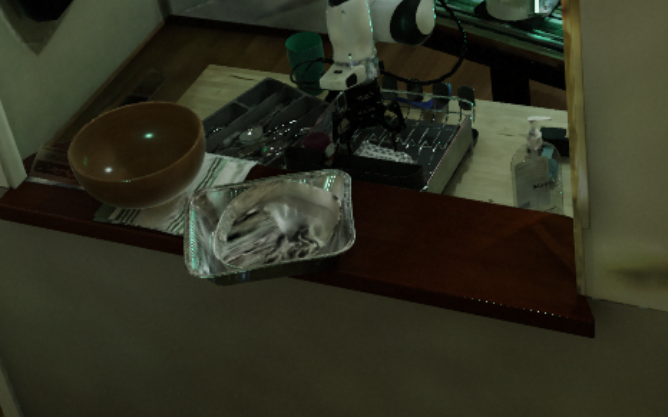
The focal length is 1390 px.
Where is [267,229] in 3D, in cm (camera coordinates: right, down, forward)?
(-12.7, 4.1, 265.1)

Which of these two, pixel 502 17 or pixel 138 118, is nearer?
pixel 138 118

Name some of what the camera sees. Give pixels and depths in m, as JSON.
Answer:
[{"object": "foil tray", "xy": [208, 204], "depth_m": 2.704}, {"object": "grey cutlery tray", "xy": [265, 90], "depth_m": 3.335}, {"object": "wooden bowl", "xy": [139, 141], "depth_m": 2.900}]

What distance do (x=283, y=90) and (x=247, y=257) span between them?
0.765 meters

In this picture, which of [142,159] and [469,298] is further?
[142,159]

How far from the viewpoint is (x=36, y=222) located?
112.67 inches

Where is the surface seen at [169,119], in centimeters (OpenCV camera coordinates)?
(-34.1, -18.5, 287.3)

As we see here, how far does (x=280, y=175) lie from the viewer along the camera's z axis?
8.877ft

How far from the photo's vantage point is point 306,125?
10.464ft

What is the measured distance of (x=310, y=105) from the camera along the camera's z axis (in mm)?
3253

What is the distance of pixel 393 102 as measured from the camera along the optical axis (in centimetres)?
283.5

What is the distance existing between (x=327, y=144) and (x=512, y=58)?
0.706 meters

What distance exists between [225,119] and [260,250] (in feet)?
2.353

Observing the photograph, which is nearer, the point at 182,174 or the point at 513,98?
the point at 182,174

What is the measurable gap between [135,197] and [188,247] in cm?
17.5

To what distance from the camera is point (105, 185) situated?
8.749 ft

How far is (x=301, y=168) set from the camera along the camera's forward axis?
284.4 cm

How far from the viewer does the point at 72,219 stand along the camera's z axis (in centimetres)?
280.9
